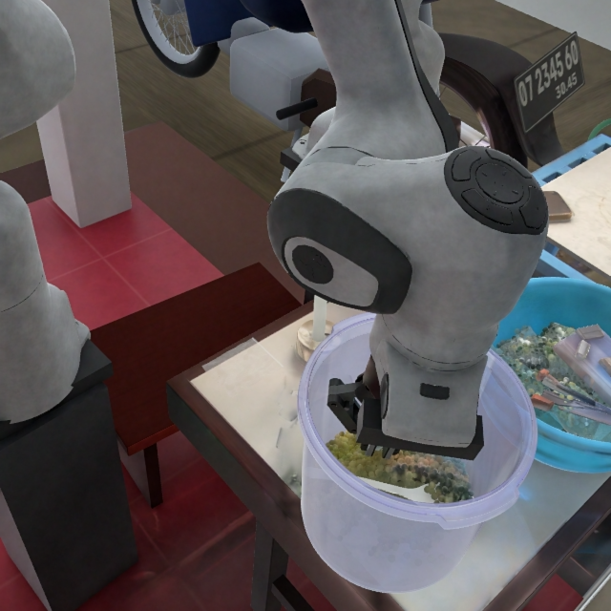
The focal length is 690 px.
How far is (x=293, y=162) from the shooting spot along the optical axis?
3.622ft

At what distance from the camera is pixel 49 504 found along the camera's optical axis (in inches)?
32.35

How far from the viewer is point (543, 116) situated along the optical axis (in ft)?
4.86

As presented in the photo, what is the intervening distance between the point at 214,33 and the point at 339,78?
68.98 inches

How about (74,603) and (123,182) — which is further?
(123,182)

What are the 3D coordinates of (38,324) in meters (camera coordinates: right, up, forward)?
(-0.261, -0.018, 0.677)

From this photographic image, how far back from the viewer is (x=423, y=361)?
49.1cm

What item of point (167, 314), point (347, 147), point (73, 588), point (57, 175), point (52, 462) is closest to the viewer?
point (347, 147)

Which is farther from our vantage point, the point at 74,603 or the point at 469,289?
the point at 74,603

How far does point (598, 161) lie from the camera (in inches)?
57.01

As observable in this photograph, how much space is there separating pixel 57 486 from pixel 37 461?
2.62 inches

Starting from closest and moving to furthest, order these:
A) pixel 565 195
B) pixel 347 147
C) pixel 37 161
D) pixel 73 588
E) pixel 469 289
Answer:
pixel 469 289, pixel 347 147, pixel 73 588, pixel 565 195, pixel 37 161

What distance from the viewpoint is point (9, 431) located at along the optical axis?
716 millimetres

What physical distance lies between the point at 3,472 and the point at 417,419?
47.7 centimetres

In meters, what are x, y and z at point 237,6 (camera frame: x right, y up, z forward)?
(-0.209, 0.916, 2.122)

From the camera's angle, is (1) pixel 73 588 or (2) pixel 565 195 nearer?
(1) pixel 73 588

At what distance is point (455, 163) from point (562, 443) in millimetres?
358

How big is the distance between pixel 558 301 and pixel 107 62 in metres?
1.05

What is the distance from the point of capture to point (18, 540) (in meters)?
0.86

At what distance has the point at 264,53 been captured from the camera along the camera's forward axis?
1.99m

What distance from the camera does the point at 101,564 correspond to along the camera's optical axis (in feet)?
3.27

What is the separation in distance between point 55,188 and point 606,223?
1211 mm

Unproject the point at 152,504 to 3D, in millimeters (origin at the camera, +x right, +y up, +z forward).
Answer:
(-250, -325, 1131)
